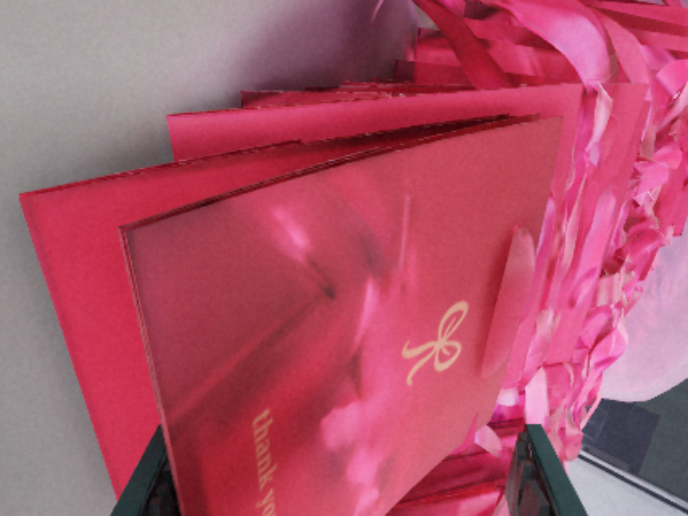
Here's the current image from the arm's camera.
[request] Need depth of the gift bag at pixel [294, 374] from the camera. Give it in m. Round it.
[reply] ~0.12 meters.
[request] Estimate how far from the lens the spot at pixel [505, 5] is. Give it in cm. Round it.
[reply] ~18 centimeters.
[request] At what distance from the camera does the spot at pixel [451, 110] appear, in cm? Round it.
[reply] ~16 centimeters.
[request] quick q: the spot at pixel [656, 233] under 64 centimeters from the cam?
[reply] Yes.
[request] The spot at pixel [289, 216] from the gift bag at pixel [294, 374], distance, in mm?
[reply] ~40 millimeters.
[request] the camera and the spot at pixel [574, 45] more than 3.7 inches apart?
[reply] Yes.
